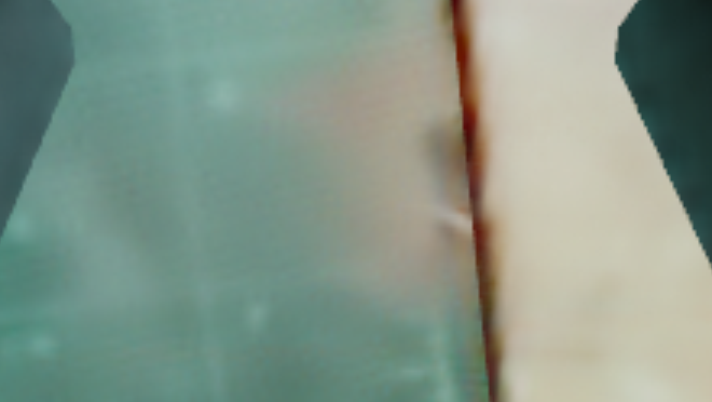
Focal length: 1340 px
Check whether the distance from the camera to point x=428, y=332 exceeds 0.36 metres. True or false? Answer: false
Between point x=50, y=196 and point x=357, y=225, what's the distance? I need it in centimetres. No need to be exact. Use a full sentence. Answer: Measured in 3D, the distance from point x=50, y=196 to point x=357, y=225 is 3 centimetres.
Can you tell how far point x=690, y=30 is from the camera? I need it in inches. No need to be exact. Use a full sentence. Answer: From the lens, point x=690, y=30 is about 4 inches away.
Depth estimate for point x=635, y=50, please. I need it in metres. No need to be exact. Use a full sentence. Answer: Seen from the camera, point x=635, y=50 lies at a depth of 0.11 metres.
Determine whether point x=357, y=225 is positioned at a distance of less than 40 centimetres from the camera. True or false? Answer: true
